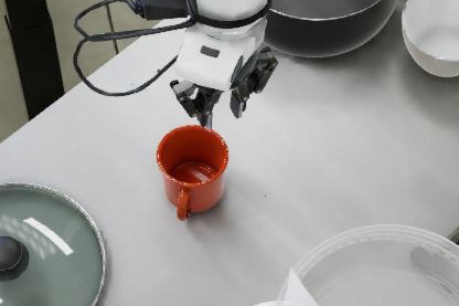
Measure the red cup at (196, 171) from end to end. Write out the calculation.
Actual size: about 11.2 cm
Opposite edges: (175, 128), (214, 205)
Size in the image = sqrt((214 - 175)^2 + (205 - 128)^2) = 86 px
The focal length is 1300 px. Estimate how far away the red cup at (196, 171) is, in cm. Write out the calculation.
Distance = focal length * actual size / size in the image = 1300 * 11.2 / 86 = 169.3 cm
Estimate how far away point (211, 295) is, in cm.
162.4
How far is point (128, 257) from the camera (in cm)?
166.3
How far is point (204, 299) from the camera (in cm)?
162.1
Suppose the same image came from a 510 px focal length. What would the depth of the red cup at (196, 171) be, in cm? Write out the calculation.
Distance = focal length * actual size / size in the image = 510 * 11.2 / 86 = 66.4 cm
